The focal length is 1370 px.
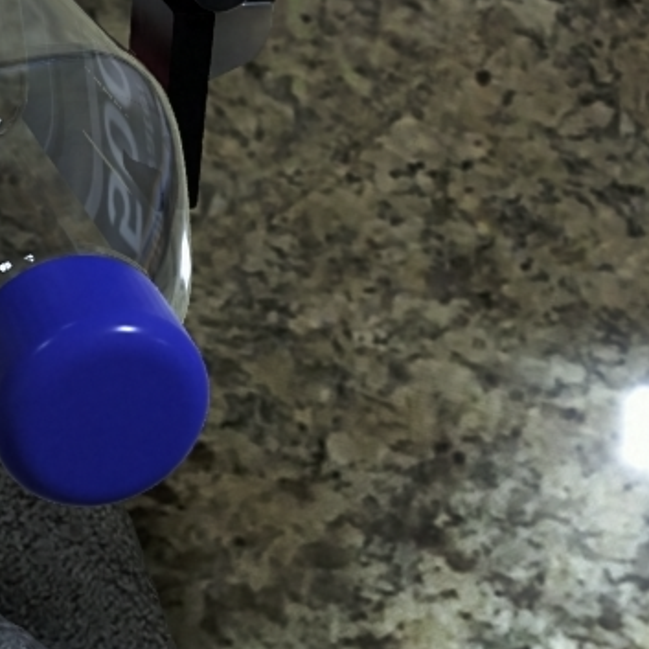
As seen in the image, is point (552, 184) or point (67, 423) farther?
point (552, 184)

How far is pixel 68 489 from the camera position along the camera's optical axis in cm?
18.2

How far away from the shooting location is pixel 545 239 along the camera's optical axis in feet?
1.411

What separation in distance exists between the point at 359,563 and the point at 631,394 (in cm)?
10.0

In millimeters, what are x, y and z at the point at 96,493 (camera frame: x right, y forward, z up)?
(-31, 184, -23)

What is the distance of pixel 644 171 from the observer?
1.463ft

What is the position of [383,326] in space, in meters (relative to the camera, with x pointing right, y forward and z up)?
(0.017, 0.409, -0.001)

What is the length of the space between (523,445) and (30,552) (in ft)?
0.491

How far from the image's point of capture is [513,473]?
1.317 feet

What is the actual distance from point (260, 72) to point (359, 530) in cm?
14.6

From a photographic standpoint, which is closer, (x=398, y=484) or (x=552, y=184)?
(x=398, y=484)

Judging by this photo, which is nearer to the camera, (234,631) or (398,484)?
(234,631)

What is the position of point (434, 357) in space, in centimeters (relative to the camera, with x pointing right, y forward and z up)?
(3.3, 40.9, -1.0)

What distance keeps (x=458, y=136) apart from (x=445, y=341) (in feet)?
0.225

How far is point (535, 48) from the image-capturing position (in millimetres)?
454

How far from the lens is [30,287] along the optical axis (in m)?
0.182

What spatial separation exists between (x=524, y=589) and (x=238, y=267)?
0.124 meters

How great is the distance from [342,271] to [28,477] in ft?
0.789

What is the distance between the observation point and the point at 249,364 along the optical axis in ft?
1.300

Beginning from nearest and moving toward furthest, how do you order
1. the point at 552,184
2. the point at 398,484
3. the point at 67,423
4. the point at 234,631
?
1. the point at 67,423
2. the point at 234,631
3. the point at 398,484
4. the point at 552,184

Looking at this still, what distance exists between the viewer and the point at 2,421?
0.175 m

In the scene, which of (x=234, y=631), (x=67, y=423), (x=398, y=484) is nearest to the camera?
(x=67, y=423)

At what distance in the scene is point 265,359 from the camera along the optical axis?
39.8 centimetres
